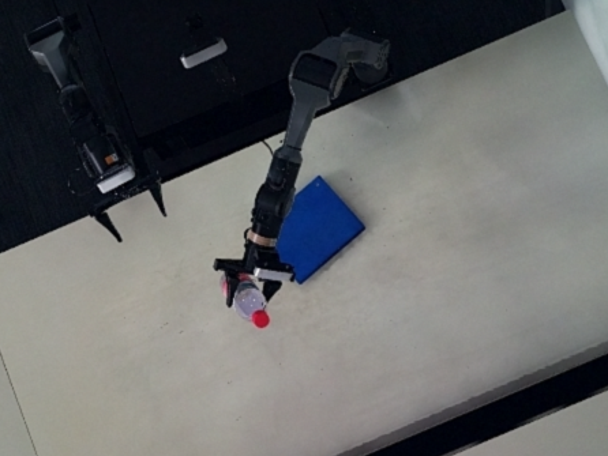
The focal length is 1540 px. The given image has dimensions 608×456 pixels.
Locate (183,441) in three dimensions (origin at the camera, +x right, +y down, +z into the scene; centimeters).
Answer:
(-25.3, 45.0, 324.4)

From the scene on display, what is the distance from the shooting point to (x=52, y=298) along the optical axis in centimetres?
336.8

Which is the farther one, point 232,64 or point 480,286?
point 232,64

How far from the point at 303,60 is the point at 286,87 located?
50.1cm

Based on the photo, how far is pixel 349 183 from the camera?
3.336 m

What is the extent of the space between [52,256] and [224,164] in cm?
42.9

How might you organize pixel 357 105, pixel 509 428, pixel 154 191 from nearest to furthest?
pixel 154 191, pixel 357 105, pixel 509 428

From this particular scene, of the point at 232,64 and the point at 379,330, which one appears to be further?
the point at 232,64

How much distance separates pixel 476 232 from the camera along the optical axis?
10.720 feet

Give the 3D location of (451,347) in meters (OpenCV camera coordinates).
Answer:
(0.308, 0.250, 3.212)

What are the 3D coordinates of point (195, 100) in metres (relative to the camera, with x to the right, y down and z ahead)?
(-0.242, -0.286, 3.448)

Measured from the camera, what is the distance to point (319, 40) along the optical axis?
11.290 ft

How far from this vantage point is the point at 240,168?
3.382 meters

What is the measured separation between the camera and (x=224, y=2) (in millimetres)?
3499

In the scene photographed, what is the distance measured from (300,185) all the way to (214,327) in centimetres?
35.9

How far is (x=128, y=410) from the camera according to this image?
3.279 metres

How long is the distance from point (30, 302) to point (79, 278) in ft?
0.394

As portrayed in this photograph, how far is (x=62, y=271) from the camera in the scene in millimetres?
3381

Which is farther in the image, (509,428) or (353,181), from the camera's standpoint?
(509,428)

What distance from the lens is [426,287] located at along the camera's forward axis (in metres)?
3.252

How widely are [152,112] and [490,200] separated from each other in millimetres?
782

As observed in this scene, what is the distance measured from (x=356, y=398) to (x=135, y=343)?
493 millimetres

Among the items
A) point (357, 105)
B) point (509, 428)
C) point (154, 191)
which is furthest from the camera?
point (509, 428)
